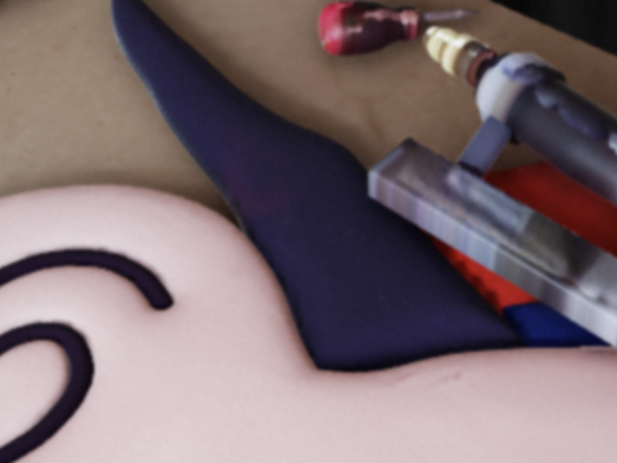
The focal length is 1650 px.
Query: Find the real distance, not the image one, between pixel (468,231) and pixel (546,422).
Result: about 11.1 cm
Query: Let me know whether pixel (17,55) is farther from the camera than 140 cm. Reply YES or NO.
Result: NO
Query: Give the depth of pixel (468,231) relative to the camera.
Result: about 84.1 cm
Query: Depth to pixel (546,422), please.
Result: about 78.5 cm
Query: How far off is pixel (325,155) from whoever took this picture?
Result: about 92.1 cm
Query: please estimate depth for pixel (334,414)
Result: about 79.6 cm
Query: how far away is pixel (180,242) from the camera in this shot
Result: about 88.4 cm
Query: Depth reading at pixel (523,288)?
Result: about 83.4 cm
